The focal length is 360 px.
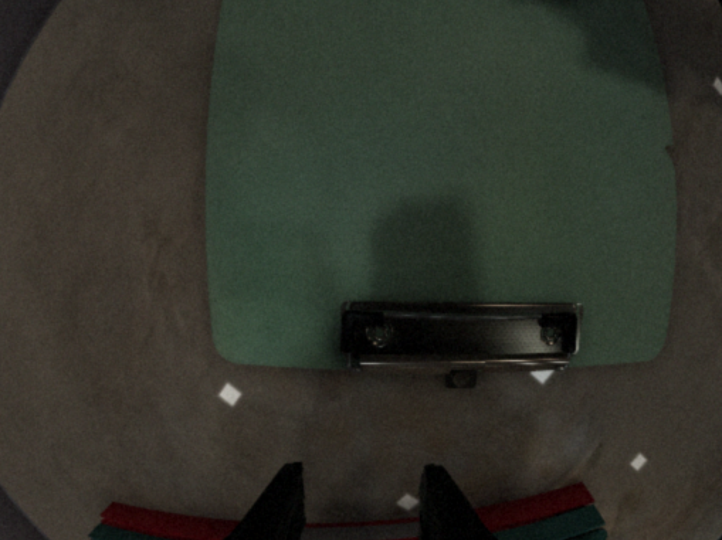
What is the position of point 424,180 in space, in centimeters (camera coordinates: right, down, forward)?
(2.5, -3.5, 13.6)

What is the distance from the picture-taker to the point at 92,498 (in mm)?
180

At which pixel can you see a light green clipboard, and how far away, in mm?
(441, 142), 134 mm

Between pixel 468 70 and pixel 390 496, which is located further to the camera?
pixel 390 496

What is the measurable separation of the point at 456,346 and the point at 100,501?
27.6cm

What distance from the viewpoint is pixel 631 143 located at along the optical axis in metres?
0.125

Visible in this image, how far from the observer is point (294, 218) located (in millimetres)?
142

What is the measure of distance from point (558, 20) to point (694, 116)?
0.092m

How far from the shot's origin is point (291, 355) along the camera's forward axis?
0.148m

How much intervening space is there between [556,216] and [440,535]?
0.124 meters

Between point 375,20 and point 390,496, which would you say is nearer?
point 375,20

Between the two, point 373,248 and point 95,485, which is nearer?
point 373,248

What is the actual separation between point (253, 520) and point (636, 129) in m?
0.201

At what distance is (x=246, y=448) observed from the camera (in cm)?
15.9

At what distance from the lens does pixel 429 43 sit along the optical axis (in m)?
0.130

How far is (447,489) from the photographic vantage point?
7.4cm

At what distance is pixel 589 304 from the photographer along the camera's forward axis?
13.5 centimetres

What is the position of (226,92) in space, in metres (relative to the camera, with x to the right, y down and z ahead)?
(-0.059, -0.079, 0.139)
